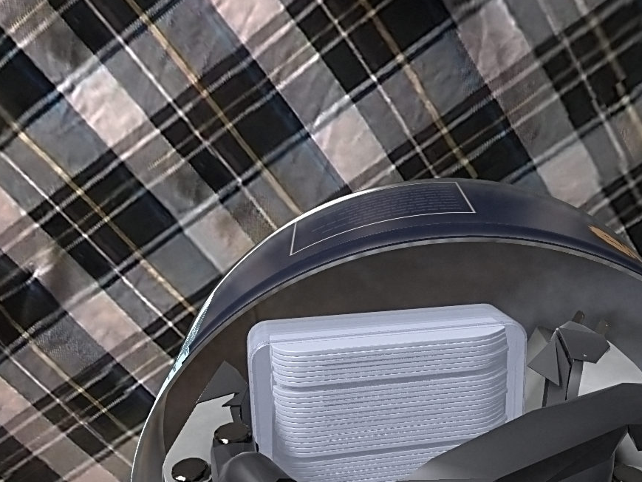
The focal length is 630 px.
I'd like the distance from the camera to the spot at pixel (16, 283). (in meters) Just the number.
0.285
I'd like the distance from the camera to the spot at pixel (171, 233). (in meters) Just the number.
0.276
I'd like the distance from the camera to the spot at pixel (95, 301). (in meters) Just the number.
0.287
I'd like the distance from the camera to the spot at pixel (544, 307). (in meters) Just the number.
0.281
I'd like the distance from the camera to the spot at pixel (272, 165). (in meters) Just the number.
0.264
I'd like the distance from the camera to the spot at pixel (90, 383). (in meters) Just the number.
0.303
